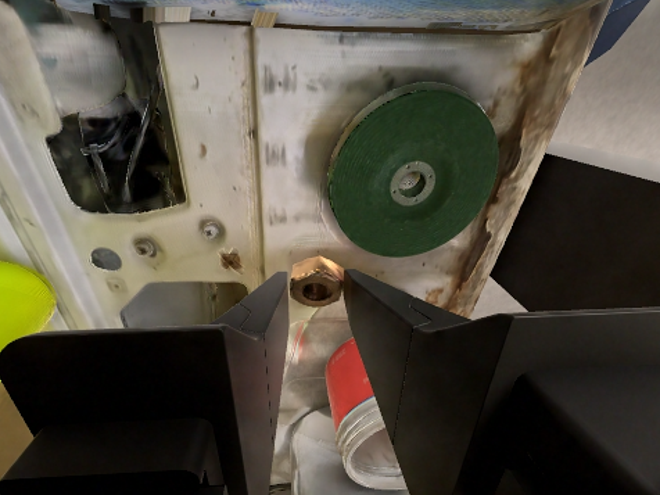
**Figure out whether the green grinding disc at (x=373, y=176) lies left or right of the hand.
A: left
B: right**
B

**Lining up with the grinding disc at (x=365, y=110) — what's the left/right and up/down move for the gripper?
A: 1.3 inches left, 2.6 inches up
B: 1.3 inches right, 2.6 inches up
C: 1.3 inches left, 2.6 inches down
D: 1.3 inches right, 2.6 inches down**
B

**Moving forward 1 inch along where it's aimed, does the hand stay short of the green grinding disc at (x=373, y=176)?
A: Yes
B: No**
A

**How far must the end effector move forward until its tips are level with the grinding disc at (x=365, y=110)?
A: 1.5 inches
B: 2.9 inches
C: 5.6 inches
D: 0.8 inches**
B

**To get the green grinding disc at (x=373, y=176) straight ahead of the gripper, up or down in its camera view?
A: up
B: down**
A

